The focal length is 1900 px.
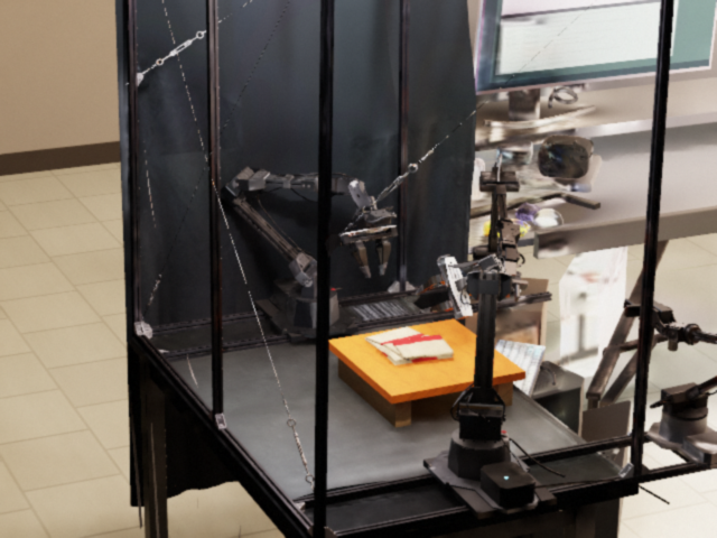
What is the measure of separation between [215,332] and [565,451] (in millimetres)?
824

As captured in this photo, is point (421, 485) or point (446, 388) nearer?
point (421, 485)

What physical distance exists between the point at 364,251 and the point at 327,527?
1.03m

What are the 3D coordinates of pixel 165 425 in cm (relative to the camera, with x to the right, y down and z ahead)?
(-51.2, 41.4, 503.3)

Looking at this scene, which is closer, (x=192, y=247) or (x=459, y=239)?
(x=192, y=247)

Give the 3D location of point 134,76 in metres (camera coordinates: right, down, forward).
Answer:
(-0.544, -0.467, 4.620)

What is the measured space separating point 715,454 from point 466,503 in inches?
23.20

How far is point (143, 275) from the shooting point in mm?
4838

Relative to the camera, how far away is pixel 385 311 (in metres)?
5.06

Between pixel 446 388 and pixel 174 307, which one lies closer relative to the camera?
pixel 446 388

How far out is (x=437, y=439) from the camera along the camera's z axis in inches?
169.87

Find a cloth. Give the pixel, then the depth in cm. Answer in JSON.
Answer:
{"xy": [404, 352], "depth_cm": 448.7}

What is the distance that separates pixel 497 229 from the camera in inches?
189.05

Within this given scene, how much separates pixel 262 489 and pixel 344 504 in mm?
189

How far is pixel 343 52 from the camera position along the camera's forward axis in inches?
191.71

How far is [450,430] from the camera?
436.0 cm

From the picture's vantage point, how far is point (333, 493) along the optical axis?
4.03 m

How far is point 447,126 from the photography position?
5162mm
